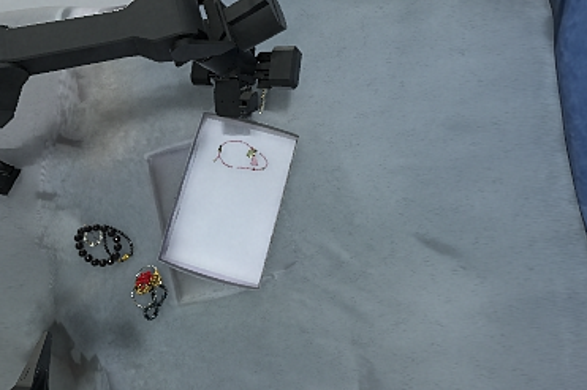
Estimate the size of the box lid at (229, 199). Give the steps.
True span ~ 32.4 cm
Edges: (206, 281), (252, 120)
Apparent span = sqrt((252 - 206)**2 + (281 - 120)**2) = 167 px
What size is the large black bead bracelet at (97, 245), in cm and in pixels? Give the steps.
True span ~ 9.3 cm
Edges: (74, 245), (121, 245)
Apparent span = 121 - 74 = 47 px
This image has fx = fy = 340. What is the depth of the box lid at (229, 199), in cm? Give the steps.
Depth = focal length * true span / apparent span = 340 * 32.4 / 167 = 66.0 cm
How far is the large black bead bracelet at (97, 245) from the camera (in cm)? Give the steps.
Depth = focal length * true span / apparent span = 340 * 9.3 / 47 = 67.3 cm
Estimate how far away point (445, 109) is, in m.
0.685
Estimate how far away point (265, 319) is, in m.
0.637
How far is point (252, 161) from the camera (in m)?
0.678
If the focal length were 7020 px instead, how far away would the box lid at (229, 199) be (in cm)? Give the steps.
Depth = focal length * true span / apparent span = 7020 * 32.4 / 167 = 1362.0 cm
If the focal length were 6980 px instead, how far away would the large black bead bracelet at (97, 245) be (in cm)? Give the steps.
Depth = focal length * true span / apparent span = 6980 * 9.3 / 47 = 1381.1 cm
